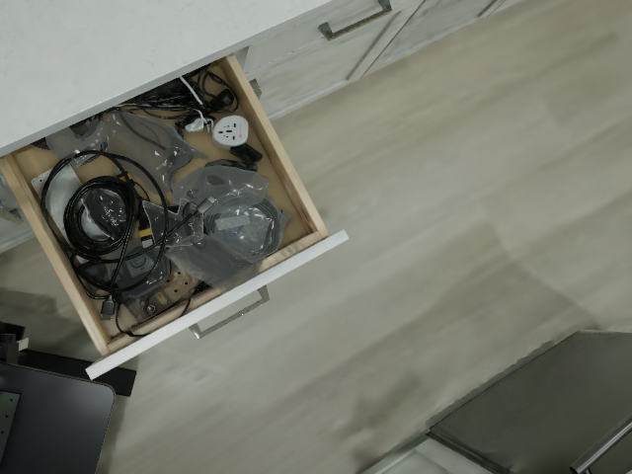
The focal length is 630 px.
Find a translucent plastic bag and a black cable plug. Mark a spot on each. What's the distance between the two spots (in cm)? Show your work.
Translucent plastic bag: pixel (187, 253), depth ≈ 100.3 cm
Black cable plug: pixel (110, 305), depth ≈ 101.7 cm
Difference in the image plane ≈ 15.3 cm
Depth difference = 101.7 - 100.3 = 1.4 cm
Distance = √(difference in the image plane² + depth difference²) = √(15.3² + 1.4²) = 15.4 cm
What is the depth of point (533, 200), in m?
2.093
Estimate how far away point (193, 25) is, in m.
0.945
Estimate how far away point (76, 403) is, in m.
1.025
